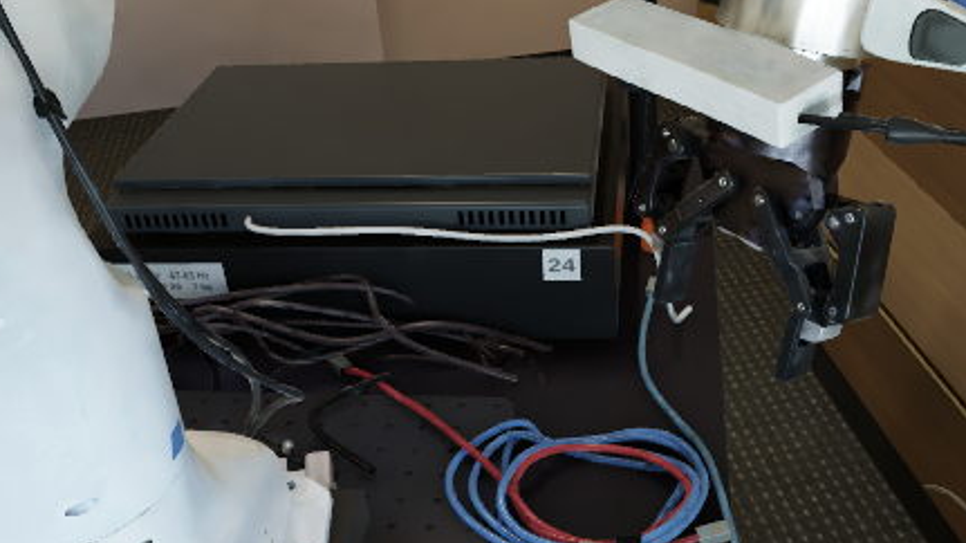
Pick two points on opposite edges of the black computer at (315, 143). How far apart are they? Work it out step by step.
Physical span: about 39.8 cm
Opposite edges: (148, 139), (598, 151)
Span in pixels = sqrt((598 - 148)^2 + (151 - 139)^2) = 450 px
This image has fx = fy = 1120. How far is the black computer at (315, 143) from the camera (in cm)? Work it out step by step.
Depth = focal length * physical span / span in pixels = 1120 * 39.8 / 450 = 99.1 cm
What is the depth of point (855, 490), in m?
1.757
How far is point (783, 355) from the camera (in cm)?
57.2
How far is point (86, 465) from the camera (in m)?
0.445
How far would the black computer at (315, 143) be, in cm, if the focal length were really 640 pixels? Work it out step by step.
Depth = focal length * physical span / span in pixels = 640 * 39.8 / 450 = 56.6 cm
